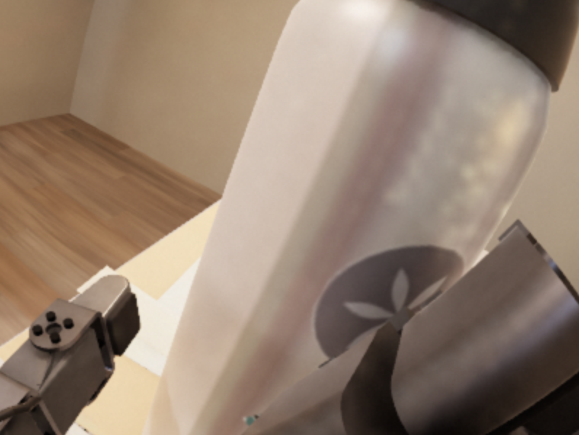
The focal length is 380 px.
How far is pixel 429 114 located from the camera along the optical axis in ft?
0.23

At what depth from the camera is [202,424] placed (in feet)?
0.41

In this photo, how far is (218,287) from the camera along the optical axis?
10.9 cm

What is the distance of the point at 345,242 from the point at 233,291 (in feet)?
0.12

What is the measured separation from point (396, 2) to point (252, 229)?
0.06m

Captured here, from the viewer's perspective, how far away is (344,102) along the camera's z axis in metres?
0.08

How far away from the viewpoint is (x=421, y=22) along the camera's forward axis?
67 millimetres

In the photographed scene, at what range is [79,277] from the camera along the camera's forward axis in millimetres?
1455

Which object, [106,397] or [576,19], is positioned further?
[106,397]

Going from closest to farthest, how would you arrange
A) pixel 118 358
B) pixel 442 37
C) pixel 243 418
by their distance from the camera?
pixel 442 37 < pixel 243 418 < pixel 118 358

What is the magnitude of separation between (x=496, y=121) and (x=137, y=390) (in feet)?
0.98

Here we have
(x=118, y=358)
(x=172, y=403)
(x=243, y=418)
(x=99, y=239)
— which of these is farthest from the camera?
(x=99, y=239)

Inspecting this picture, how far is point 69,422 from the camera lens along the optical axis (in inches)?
4.23

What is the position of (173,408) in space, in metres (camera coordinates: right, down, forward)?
(-0.044, 0.078, 0.138)

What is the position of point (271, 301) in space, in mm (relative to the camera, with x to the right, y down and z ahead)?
(-4, 22, 97)

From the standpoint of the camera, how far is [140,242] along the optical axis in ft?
6.03

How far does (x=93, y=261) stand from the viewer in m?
1.57

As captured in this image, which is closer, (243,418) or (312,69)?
(312,69)

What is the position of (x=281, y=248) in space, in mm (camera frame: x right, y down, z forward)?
(-2, 7, 92)

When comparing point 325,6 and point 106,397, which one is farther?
point 106,397

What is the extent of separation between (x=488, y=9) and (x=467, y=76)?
0.01 metres

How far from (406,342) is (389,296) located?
40mm
